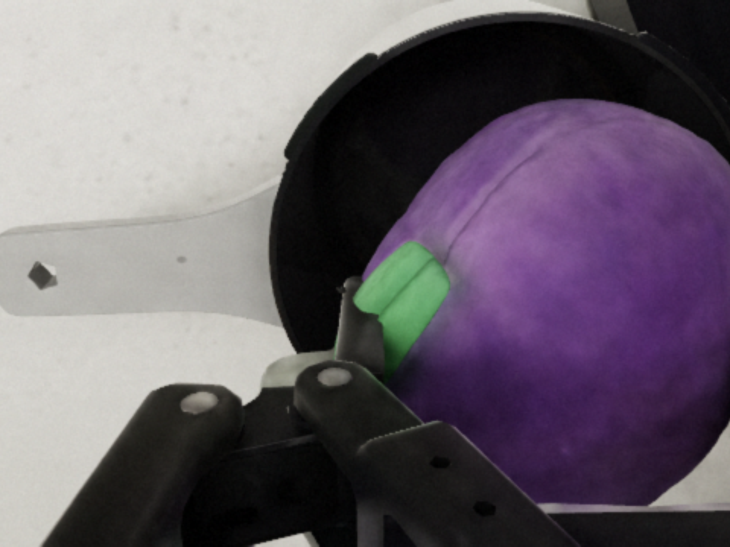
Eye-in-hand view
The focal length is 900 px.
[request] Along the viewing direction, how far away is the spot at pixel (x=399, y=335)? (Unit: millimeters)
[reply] about 145 millimeters
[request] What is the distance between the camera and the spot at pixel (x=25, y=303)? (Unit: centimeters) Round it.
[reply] about 23 centimeters
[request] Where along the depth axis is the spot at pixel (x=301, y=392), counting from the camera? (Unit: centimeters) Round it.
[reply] about 12 centimeters
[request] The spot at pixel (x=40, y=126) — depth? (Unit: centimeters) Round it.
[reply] about 28 centimeters
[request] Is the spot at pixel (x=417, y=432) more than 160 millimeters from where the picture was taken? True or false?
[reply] false
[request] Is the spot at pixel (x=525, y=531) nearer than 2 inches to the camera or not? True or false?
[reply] false
